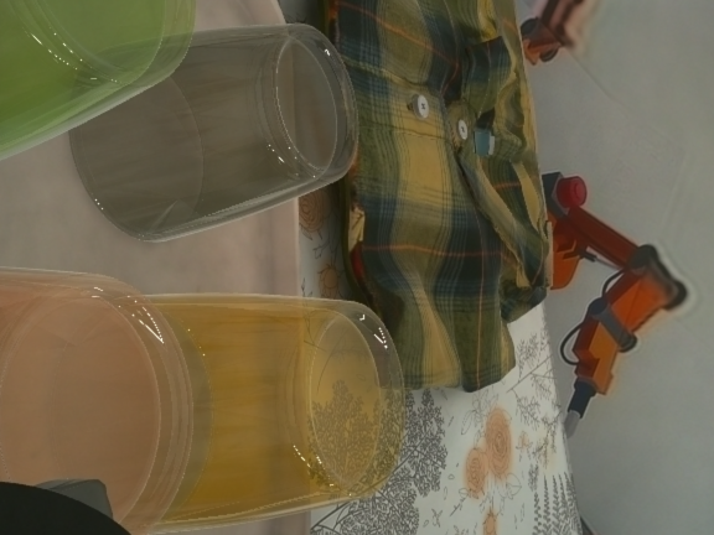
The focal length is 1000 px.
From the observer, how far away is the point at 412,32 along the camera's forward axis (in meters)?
0.519

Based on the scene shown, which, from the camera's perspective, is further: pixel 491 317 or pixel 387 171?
pixel 491 317

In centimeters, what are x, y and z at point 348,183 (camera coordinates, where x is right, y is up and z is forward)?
(-0.4, 4.0, 47.8)

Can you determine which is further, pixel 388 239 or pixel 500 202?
pixel 500 202

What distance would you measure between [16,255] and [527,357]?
45.1 centimetres

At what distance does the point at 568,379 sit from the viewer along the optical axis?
81.5 cm

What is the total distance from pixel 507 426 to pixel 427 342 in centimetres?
19.6

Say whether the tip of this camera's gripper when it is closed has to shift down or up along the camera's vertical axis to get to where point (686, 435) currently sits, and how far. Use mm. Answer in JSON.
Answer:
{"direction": "down", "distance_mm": 101}

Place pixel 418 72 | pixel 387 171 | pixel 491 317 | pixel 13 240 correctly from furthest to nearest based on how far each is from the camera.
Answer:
1. pixel 491 317
2. pixel 418 72
3. pixel 387 171
4. pixel 13 240

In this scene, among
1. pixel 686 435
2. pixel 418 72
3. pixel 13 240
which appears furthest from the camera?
pixel 686 435

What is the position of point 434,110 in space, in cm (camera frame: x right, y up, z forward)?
(4.1, 8.4, 53.1)

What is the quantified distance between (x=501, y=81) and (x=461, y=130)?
0.191ft

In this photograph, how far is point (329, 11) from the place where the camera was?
0.464 meters

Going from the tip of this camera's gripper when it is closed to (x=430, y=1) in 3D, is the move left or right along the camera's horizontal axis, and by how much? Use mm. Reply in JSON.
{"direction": "right", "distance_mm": 32}

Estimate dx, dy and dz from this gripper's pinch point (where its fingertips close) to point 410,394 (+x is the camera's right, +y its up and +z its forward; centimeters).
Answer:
(2.0, -3.8, 40.1)

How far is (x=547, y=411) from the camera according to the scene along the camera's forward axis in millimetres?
726

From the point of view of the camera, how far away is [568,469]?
29.53 inches

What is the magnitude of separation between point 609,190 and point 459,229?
0.917 ft

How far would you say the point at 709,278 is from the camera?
29.51 inches

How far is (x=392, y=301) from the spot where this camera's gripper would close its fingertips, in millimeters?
321

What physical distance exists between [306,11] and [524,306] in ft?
0.816

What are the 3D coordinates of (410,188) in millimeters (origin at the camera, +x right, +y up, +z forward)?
(27, 40, 502)

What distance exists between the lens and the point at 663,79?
74.7cm

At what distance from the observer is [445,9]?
1.866ft

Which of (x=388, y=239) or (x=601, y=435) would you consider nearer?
(x=388, y=239)

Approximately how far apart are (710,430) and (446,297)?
32.9 centimetres

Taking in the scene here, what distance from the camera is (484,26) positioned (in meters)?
0.603
